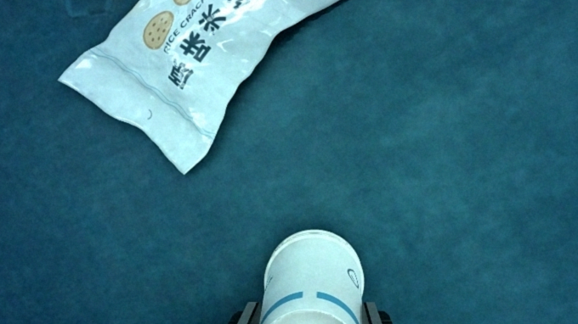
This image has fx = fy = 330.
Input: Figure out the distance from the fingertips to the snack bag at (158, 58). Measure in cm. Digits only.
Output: 20.2
